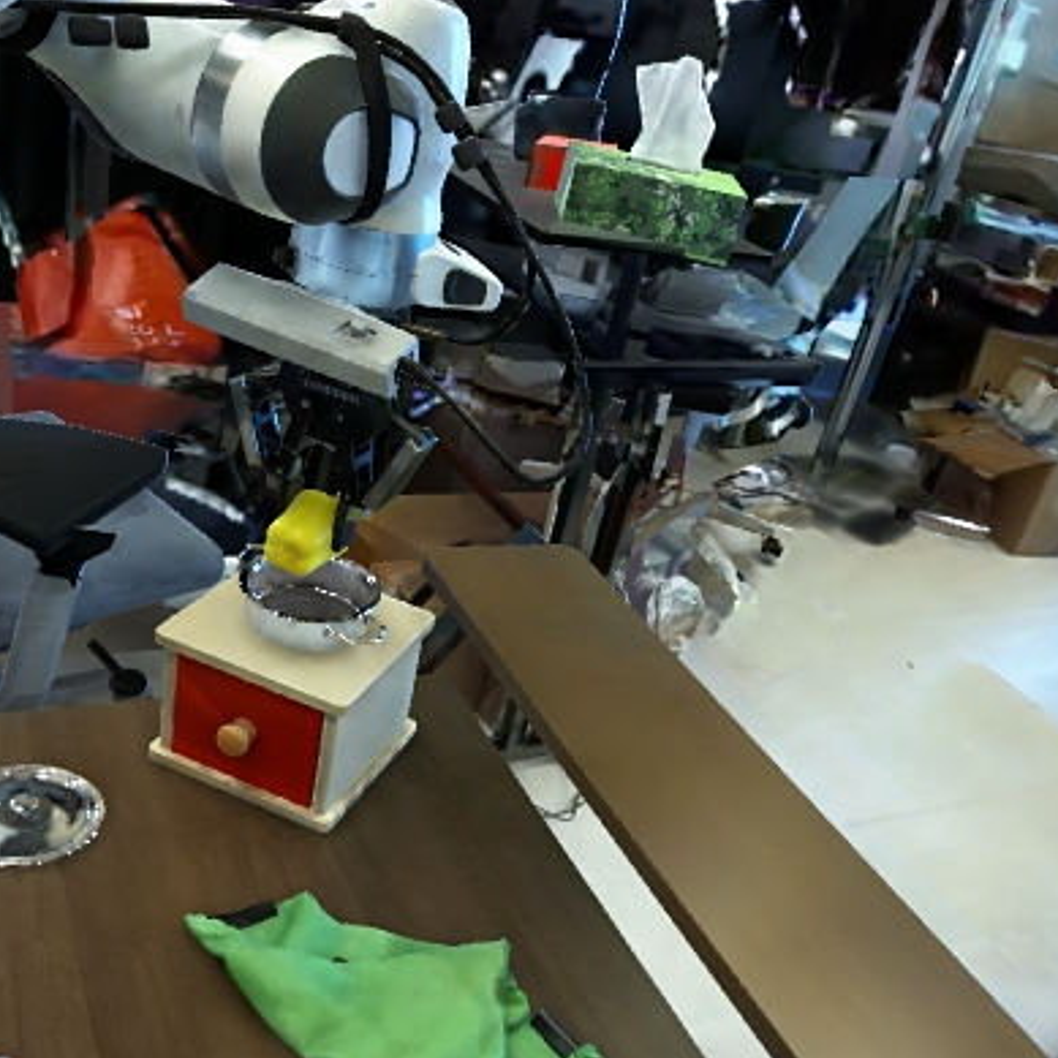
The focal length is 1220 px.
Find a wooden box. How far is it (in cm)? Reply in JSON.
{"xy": [254, 746], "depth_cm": 85.7}
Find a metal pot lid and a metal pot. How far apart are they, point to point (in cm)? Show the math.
Metal pot lid: at (61, 806), depth ≈ 82.1 cm
Metal pot: at (289, 607), depth ≈ 89.7 cm
Gap in the image plane ≈ 18.8 cm
Depth gap = 89.7 - 82.1 = 7.6 cm
Total distance = sqrt(gap in the image plane^2 + depth gap^2) = sqrt(18.8^2 + 7.6^2) = 20.3 cm
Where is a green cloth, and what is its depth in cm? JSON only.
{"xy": [425, 1056], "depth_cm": 69.8}
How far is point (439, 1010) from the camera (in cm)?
72.3
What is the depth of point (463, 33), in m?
0.691
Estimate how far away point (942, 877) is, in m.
2.166
